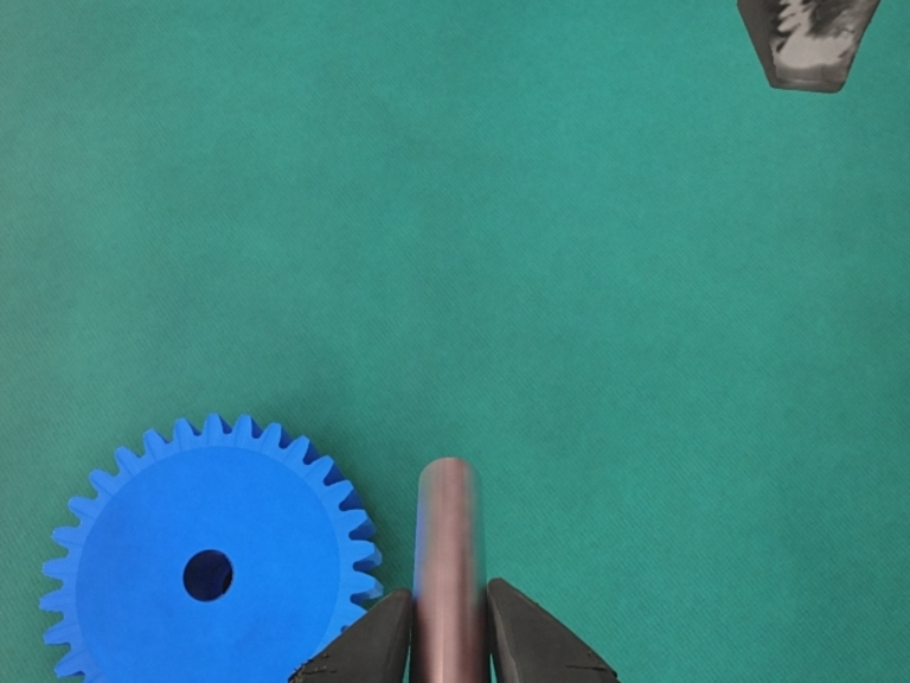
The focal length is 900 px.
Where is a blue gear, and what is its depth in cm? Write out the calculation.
Pixel: (165, 618)
Opposite edges: (67, 548), (376, 548)
Size in the image = 376 - 67 = 309 px
Actual size ≈ 9.1 cm
Distance = focal length * actual size / size in the image = 900 * 9.1 / 309 = 26.5 cm
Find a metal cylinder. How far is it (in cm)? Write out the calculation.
Pixel: (452, 568)
Opposite edges: (414, 570), (486, 570)
Size in the image = 486 - 414 = 72 px
Actual size ≈ 1.2 cm
Distance = focal length * actual size / size in the image = 900 * 1.2 / 72 = 15.0 cm
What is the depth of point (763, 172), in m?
0.360
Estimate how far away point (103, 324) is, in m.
0.337
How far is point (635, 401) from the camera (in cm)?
32.8
